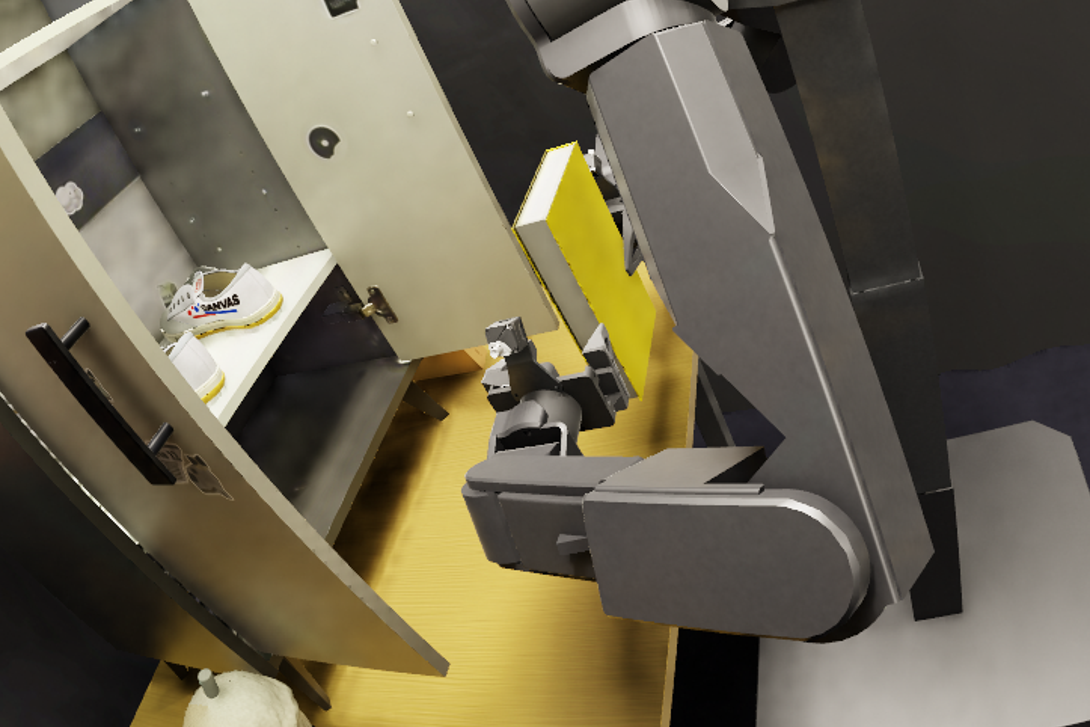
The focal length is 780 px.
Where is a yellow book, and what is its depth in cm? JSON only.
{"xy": [560, 242], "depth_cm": 75.8}
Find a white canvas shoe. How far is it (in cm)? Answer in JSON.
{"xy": [222, 294], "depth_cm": 87.1}
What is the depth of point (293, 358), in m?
1.161
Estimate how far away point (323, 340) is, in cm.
112.3
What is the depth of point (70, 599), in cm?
71.5
